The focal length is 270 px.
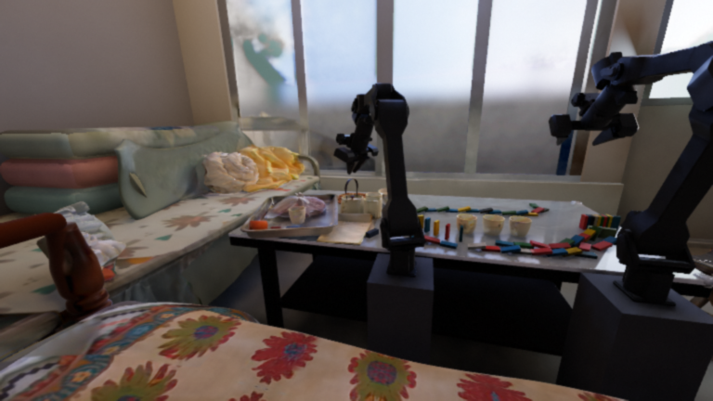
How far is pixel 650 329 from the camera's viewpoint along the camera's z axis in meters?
0.477

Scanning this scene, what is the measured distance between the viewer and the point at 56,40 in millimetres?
1502

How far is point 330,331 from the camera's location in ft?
3.569

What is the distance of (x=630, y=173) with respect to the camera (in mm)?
1742

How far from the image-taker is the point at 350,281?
115.6 cm

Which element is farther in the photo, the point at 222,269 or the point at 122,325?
the point at 222,269

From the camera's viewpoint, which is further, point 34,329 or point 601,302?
point 34,329

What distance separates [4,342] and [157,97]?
204.1 centimetres

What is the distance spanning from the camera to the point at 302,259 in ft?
5.496

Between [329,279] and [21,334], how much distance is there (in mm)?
839

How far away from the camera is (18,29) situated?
1362mm

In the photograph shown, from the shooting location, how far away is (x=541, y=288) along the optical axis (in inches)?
42.58

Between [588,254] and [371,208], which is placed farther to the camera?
[371,208]

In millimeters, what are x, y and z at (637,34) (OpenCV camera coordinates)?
(1590, -938, 1546)

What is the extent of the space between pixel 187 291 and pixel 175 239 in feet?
0.630

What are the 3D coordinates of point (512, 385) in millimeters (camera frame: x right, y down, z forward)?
(253, 300, 442)

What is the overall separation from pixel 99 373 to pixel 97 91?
1.990 m
